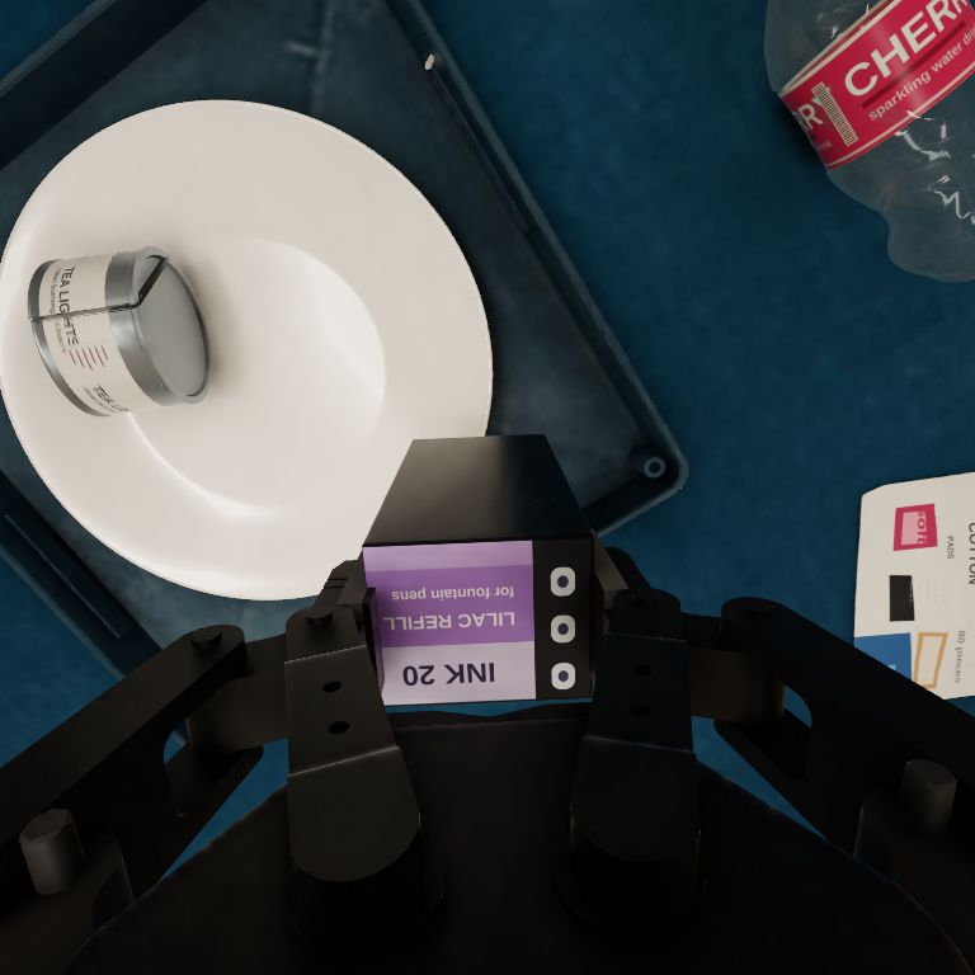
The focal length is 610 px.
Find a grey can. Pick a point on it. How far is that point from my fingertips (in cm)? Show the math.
Where the fingertips would meet: pixel (481, 578), depth ≈ 15.4 cm
Grey can: pixel (141, 339), depth ≈ 21.2 cm
Forward = object depth − fingertip depth = 21.2 − 15.4 = 5.8 cm
Right of the fingertips ≈ -11.8 cm
Down from the fingertips ≈ -7.4 cm
Straight-line distance = √(forward² + right² + down²) = √(5.8² + (-11.8)² + (-7.4)²) = 15.1 cm
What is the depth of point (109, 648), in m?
0.288
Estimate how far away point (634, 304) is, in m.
0.283
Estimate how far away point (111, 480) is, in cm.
27.7
